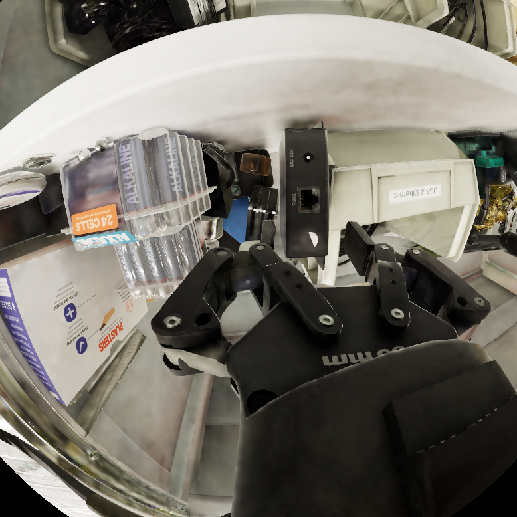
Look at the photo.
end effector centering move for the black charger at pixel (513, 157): 28.5 centimetres to the right, then 8.4 centimetres up
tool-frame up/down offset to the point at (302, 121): 7.6 centimetres up
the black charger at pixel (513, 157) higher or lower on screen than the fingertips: higher
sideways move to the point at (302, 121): 0.6 centimetres to the left
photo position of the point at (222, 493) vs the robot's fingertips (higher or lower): lower
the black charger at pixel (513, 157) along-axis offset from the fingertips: 4.5 centimetres
